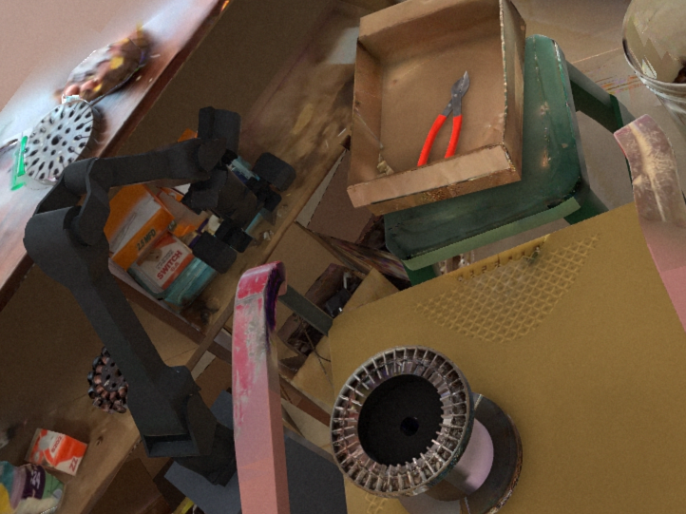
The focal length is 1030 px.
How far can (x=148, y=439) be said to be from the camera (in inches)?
50.25

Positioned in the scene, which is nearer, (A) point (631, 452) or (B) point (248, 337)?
(A) point (631, 452)

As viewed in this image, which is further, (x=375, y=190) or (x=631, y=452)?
(x=375, y=190)

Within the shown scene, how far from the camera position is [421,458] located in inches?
40.12

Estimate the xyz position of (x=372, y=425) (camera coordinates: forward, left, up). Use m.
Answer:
(1.092, -0.032, -0.179)

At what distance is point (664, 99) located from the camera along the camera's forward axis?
5.152 feet

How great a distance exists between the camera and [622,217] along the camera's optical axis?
1.192 m

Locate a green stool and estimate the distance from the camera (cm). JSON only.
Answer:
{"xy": [549, 142], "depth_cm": 130.4}

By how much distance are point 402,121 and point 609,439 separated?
0.567m

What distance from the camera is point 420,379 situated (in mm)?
1076

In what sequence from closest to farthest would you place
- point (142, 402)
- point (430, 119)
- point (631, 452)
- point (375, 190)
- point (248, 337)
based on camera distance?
point (631, 452)
point (248, 337)
point (142, 402)
point (375, 190)
point (430, 119)

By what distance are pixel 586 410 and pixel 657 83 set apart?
2.012 ft

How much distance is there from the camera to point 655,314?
3.666 ft

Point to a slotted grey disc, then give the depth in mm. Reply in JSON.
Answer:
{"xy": [57, 146], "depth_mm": 1334}

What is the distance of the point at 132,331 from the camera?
3.921 feet

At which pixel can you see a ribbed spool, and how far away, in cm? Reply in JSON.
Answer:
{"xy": [414, 418], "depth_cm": 107.8}

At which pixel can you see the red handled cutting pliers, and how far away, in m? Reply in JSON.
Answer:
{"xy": [457, 90], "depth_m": 1.414}

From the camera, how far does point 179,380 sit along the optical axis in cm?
123.7

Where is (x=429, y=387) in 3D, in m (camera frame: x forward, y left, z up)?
(1.078, -0.091, -0.137)

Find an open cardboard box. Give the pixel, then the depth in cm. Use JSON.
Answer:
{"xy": [436, 51], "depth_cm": 147.6}

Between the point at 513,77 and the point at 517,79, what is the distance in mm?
19
